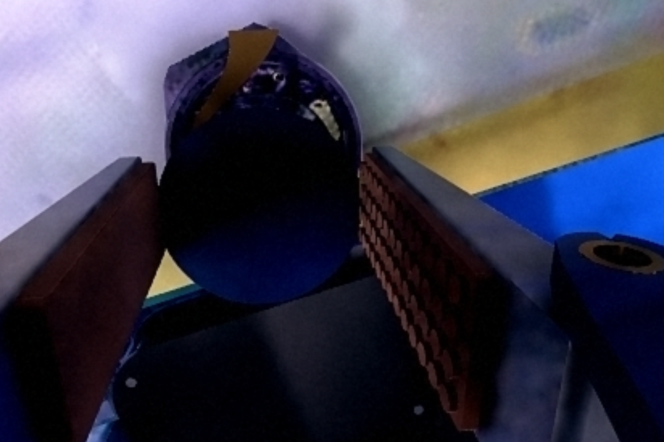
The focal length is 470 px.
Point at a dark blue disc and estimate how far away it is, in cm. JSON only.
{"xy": [253, 176], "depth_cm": 9.7}
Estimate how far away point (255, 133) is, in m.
0.09
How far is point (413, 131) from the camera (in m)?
0.12
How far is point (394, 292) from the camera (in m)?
0.08
